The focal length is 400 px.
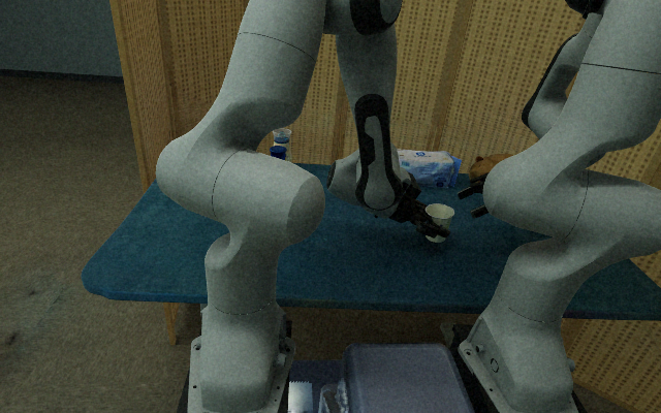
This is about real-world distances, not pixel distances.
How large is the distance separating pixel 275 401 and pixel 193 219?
1.950ft

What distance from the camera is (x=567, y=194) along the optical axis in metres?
0.555

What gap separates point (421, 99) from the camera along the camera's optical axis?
1.917 metres

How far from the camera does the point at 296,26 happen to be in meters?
0.496

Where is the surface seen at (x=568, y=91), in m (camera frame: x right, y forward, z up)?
(0.912, 1.527, 0.441)

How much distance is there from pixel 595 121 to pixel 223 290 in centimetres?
55.9

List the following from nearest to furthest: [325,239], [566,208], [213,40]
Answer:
[566,208], [325,239], [213,40]

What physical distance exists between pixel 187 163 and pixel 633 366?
1.696m

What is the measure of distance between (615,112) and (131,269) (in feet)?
3.048

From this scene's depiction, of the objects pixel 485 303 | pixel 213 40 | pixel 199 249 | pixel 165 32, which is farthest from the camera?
pixel 213 40

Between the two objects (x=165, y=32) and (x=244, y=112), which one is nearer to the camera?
(x=244, y=112)

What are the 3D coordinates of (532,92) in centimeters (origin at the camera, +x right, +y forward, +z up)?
(83.1, 163.9, 46.9)

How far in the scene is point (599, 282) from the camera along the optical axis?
0.995 m

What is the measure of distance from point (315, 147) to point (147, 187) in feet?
3.368

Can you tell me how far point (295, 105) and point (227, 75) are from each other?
96 mm

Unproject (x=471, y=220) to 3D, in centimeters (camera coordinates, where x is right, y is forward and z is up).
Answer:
(42.5, 120.3, -4.2)

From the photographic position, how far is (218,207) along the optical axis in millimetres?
515

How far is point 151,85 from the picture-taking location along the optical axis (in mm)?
1339

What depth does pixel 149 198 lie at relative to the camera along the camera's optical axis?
1154mm

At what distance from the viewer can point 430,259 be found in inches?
40.03

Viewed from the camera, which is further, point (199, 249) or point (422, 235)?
point (422, 235)

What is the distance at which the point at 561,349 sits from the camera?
2.192 ft
